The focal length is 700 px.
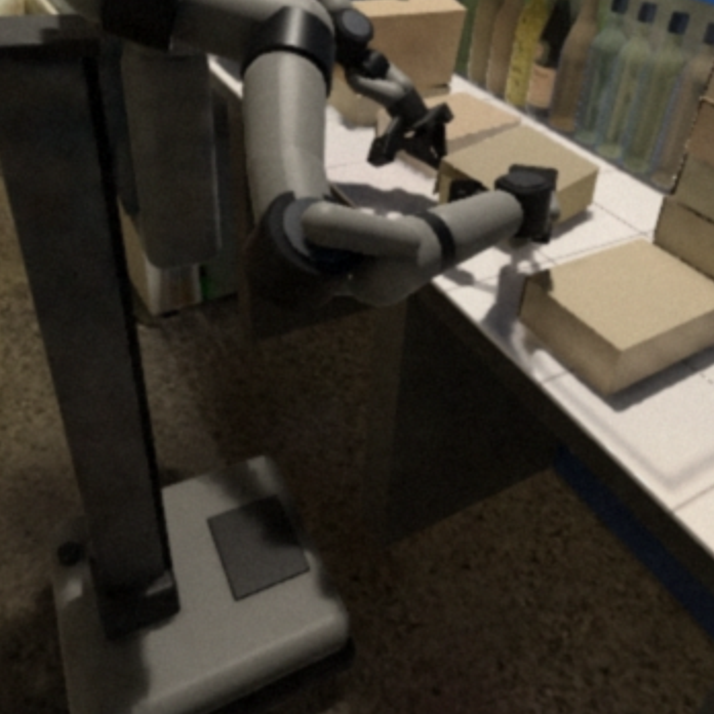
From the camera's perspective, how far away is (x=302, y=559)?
1.479m

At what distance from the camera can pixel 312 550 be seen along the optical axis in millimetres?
1510

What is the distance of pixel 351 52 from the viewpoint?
99.7 cm

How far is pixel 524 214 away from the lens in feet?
2.370

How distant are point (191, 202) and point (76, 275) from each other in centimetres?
17.4

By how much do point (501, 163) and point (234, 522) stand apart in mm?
924

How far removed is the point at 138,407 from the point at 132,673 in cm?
50.5

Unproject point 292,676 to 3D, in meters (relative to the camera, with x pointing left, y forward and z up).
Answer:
(0.111, 1.408, -0.577)

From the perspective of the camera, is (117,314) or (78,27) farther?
(117,314)

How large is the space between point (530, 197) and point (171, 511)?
1126 millimetres

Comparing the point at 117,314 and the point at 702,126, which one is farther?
the point at 117,314

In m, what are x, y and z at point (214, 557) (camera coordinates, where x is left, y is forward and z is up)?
(0.272, 1.488, -0.383)

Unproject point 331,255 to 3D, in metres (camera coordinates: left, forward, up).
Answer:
(0.020, 0.561, 0.082)

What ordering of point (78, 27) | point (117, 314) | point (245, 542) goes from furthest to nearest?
point (245, 542) > point (117, 314) > point (78, 27)

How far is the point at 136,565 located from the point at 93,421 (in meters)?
0.349

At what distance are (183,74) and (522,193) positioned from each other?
0.398 metres

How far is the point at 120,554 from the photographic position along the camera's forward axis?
4.178 ft

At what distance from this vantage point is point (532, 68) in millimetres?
1424

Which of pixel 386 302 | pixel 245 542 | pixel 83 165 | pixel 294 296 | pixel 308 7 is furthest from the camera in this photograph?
pixel 245 542

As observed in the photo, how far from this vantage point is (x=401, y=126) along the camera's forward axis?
1039 millimetres

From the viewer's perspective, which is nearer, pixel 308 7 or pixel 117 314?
pixel 308 7

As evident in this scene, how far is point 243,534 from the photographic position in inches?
59.80

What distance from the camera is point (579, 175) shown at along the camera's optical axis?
41.81 inches
